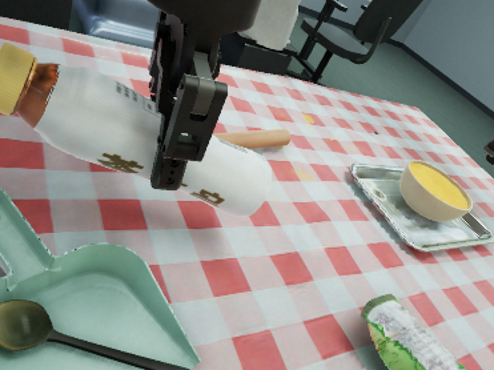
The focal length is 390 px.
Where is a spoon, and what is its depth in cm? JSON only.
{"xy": [13, 325], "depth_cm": 25.3}
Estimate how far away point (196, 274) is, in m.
0.355
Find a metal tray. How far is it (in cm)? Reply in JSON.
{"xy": [461, 233], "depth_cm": 64.2}
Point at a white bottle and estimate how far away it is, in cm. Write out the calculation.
Location: (121, 135)
Endpoints: (75, 156), (108, 77)
Apparent size = √((108 - 75)² + (156 - 77)²) = 86 px
Actual size ≈ 5.9 cm
Depth = focal length × actual size / apparent size = 390 × 5.9 / 86 = 26.8 cm
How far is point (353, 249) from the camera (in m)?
0.484
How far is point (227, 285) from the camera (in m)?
0.360
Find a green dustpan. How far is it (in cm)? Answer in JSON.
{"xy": [93, 294], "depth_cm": 29.5}
